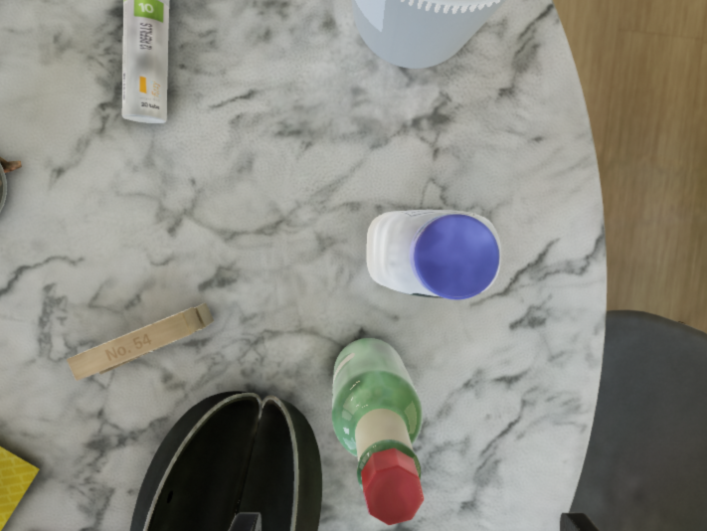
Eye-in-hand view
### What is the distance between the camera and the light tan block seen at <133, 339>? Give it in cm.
31.5 centimetres, roughly.

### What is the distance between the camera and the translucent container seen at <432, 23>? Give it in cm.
26.2 centimetres, roughly.

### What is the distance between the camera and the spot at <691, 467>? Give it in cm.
70.8 centimetres, roughly.

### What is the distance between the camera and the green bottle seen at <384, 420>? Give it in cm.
23.7 centimetres, roughly.

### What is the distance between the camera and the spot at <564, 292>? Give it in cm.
37.0 centimetres, roughly.

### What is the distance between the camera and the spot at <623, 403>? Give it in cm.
68.0 centimetres, roughly.

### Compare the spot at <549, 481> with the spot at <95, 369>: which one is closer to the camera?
The spot at <95, 369> is nearer the lens.

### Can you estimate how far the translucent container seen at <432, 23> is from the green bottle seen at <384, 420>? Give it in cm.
My estimate is 19.7 centimetres.

